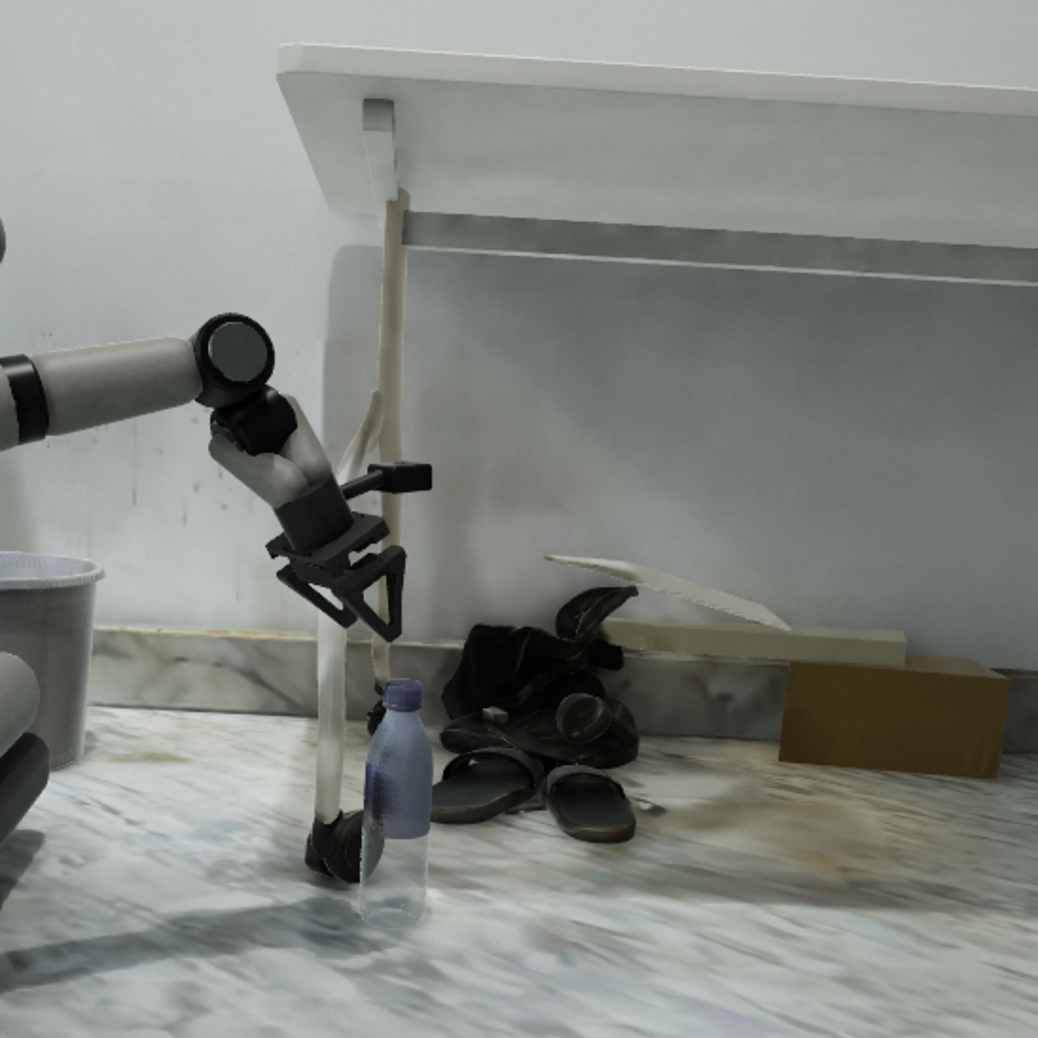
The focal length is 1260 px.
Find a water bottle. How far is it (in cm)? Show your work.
Pixel: (394, 739)
Edge pixels: (390, 929), (402, 712)
Span in the image = sqrt((402 - 390)**2 + (929 - 712)**2) = 217 px
Physical span ~ 19.2 cm
Distance = focal length * physical span / span in the image = 1260 * 19.2 / 217 = 111.5 cm
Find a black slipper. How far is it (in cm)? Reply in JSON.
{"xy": [457, 798], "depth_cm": 146.2}
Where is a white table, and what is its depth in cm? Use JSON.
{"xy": [747, 167], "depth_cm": 131.5}
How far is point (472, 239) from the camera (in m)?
1.50
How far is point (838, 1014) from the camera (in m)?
1.00
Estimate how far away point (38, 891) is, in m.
1.16
